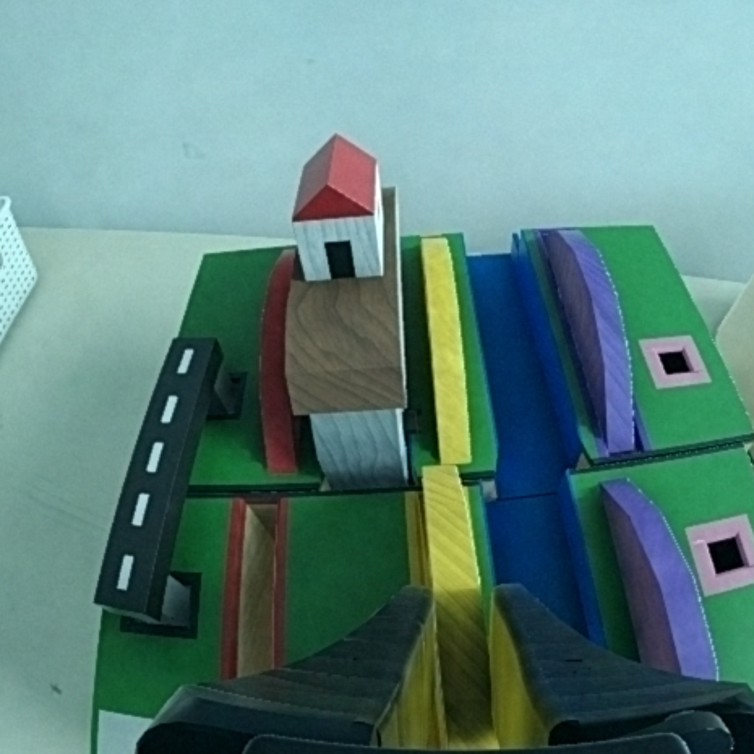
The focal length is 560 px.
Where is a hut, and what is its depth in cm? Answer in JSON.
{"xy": [338, 180], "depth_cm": 14.9}
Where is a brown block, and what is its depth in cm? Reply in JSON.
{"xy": [328, 315], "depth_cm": 16.0}
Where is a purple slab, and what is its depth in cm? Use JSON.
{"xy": [571, 250], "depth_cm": 21.3}
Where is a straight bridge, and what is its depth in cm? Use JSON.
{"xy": [138, 571], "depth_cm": 12.5}
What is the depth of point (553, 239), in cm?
23.9
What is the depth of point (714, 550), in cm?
16.9
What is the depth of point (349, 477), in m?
0.17
